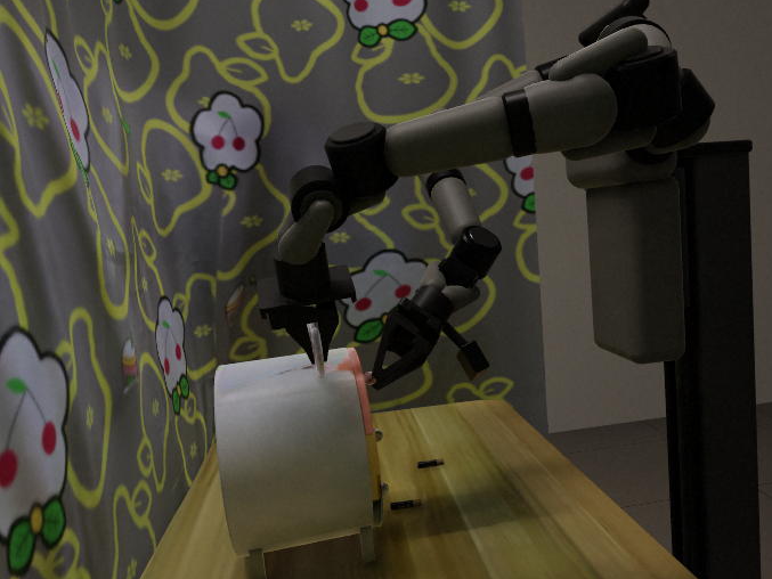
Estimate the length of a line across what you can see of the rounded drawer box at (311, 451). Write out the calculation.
Physical size ≈ 17.2 cm
Opposite edges: (217, 463), (376, 443)
Apparent size = √((376 - 217)² + (463 - 443)²) = 160 px
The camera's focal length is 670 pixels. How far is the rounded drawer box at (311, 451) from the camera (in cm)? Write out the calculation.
Depth = focal length · physical size / apparent size = 670 · 17.2 / 160 = 72.0 cm
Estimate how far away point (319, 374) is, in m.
0.768
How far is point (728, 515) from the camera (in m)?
1.117
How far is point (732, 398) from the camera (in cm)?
109.8
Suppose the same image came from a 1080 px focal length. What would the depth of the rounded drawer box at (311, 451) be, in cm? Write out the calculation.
Depth = focal length · physical size / apparent size = 1080 · 17.2 / 160 = 116.1 cm
